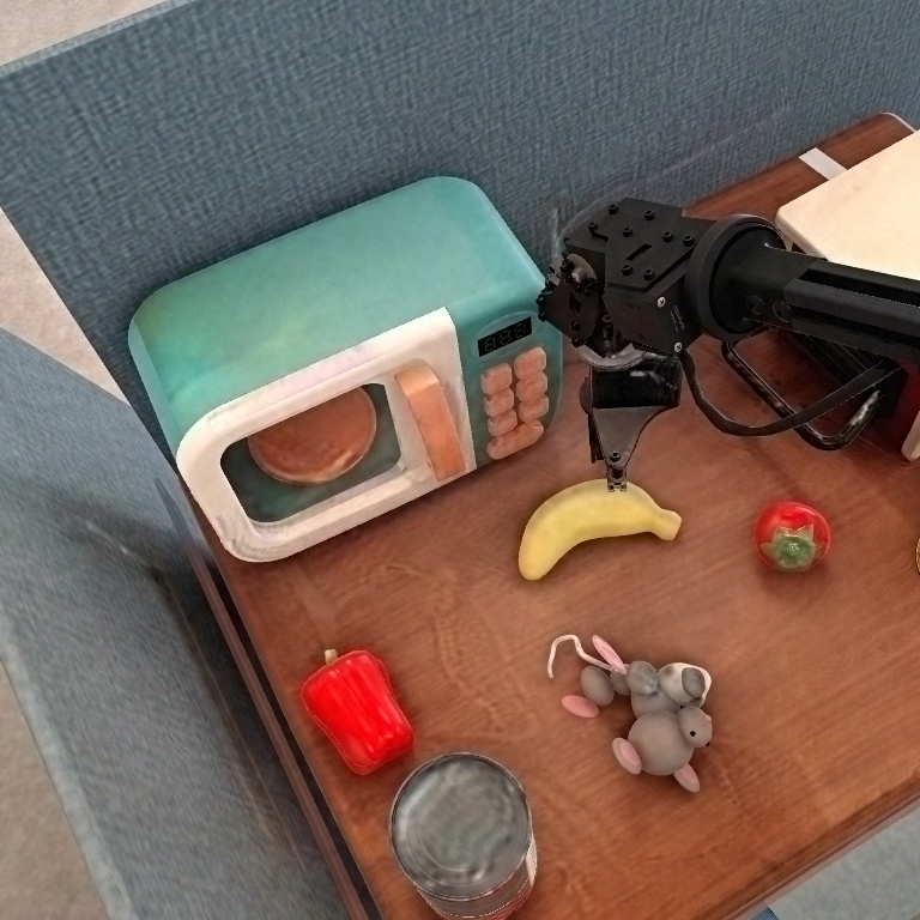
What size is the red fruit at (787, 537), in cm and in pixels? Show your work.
Actual size ~ 4.0 cm
Edge pixels: (754, 537), (830, 537)
Apparent size = 830 - 754 = 76 px
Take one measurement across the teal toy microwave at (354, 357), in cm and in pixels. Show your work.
Actual size ~ 17.1 cm
Edge pixels: (299, 228), (414, 498)
Apparent size = sqrt((414 - 299)**2 + (498 - 228)**2) = 293 px
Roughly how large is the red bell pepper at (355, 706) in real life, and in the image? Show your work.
Actual size ~ 6.7 cm
Edge pixels: (324, 652), (387, 760)
Apparent size = sqrt((387 - 324)**2 + (760 - 652)**2) = 125 px
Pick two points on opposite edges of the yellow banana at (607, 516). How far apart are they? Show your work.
Actual size ~ 8.1 cm
Edge pixels: (521, 542), (655, 503)
Apparent size = sqrt((655 - 521)**2 + (542 - 503)**2) = 140 px
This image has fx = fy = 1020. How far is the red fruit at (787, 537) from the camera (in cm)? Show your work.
Distance = focal length * actual size / apparent size = 1020 * 4.0 / 76 = 53.7 cm
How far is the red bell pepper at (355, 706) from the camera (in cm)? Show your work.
Distance = focal length * actual size / apparent size = 1020 * 6.7 / 125 = 54.7 cm
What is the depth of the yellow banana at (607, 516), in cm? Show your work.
Distance = focal length * actual size / apparent size = 1020 * 8.1 / 140 = 59.0 cm
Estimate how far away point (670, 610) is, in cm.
57.7
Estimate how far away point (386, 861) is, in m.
0.522
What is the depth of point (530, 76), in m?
0.576
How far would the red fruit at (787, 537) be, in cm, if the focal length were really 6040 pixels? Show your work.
Distance = focal length * actual size / apparent size = 6040 * 4.0 / 76 = 317.9 cm
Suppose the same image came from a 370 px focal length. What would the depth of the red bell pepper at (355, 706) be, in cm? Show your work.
Distance = focal length * actual size / apparent size = 370 * 6.7 / 125 = 19.8 cm
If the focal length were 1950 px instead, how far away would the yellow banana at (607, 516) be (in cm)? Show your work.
Distance = focal length * actual size / apparent size = 1950 * 8.1 / 140 = 112.8 cm
